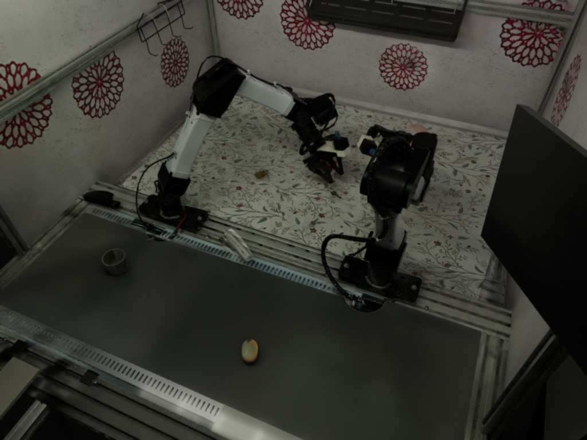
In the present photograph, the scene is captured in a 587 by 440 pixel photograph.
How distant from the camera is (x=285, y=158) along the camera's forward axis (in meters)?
1.52

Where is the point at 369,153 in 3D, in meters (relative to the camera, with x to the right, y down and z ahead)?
(0.184, -0.162, 1.110)

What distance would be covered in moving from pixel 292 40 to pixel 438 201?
0.82m

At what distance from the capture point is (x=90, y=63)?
4.108 feet

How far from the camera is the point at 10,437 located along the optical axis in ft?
2.99

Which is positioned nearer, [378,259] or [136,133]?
[378,259]

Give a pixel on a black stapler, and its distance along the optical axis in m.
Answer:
(99,197), 1.334 m

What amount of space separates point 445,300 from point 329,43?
101.7 cm

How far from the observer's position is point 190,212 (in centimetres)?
130.7

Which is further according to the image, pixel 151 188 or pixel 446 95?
pixel 446 95

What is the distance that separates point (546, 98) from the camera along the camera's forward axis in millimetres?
1446

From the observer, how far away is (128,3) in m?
1.36

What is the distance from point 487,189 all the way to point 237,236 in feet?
2.54

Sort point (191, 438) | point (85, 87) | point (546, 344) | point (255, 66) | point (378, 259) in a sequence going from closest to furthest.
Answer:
point (546, 344) < point (191, 438) < point (378, 259) < point (85, 87) < point (255, 66)

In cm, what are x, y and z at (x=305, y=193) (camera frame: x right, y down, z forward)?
(3.7, -7.9, 139.4)

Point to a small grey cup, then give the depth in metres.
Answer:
(114, 263), 1.205 metres

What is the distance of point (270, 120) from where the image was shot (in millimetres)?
1674

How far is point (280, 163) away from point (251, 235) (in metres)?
0.33

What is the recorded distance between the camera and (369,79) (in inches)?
66.40
